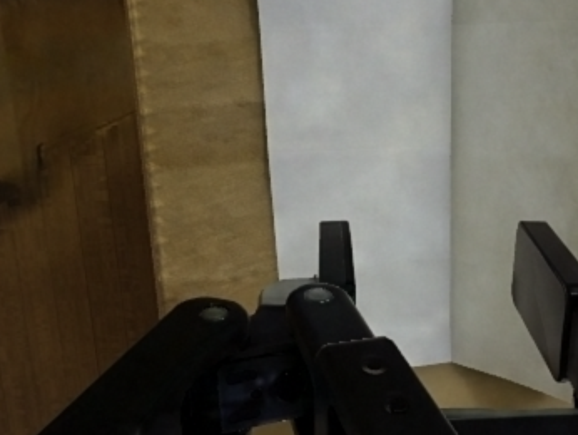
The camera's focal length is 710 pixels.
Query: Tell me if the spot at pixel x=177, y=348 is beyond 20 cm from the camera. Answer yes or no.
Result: No
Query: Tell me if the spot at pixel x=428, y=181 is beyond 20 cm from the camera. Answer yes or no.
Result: Yes
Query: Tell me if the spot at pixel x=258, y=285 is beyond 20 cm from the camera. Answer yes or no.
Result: Yes
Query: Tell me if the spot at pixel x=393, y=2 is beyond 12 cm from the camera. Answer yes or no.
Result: Yes
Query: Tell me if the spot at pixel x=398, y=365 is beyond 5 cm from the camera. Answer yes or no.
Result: Yes
